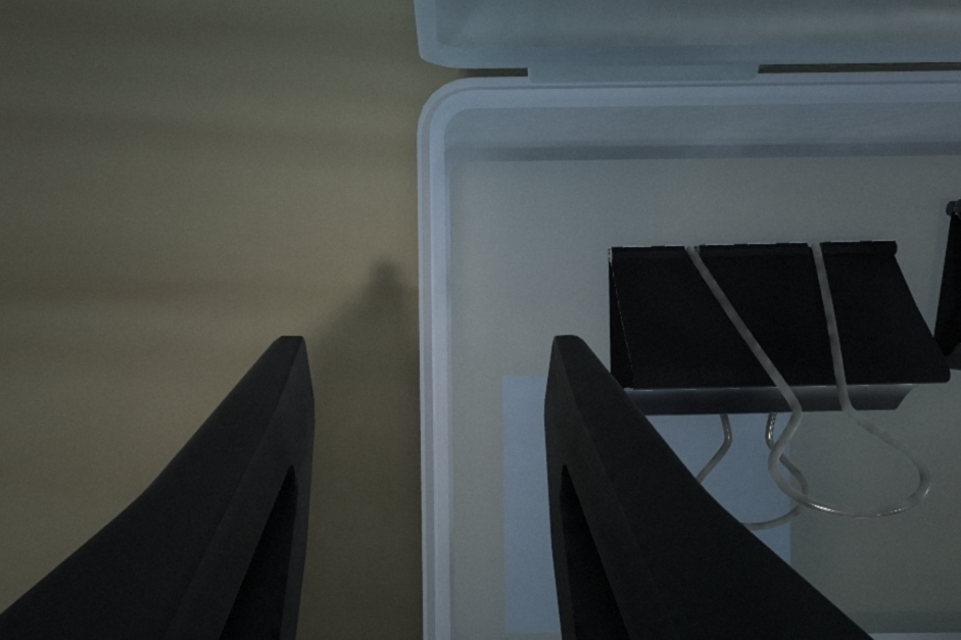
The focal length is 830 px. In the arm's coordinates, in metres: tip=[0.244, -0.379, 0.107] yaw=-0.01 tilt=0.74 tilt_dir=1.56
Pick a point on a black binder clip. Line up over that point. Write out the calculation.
Black binder clip: at (833, 332)
Where the gripper would land: (430, 365)
Error right in the image ≈ 0.063 m
Error up in the image ≈ 0.004 m
Image right, in the arm's axes = (cos(yaw), sin(yaw)) = (cos(-0.01), sin(-0.01)) = (1.000, -0.010)
Image up, in the arm's axes = (-sin(yaw), cos(yaw)) = (0.010, 1.000)
Move = error right · image right + error up · image up = 0.063 · (1.000, -0.010) + 0.004 · (0.010, 1.000) = (0.063, 0.003) m
Target = tip + move = (0.244, -0.379) + (0.063, 0.003) = (0.307, -0.376) m
Distance to move = √(0.063² + 0.003²) = 0.063 m
Lined up before the move (within 0.02 m)? 0.063 ≥ 0.02, so no
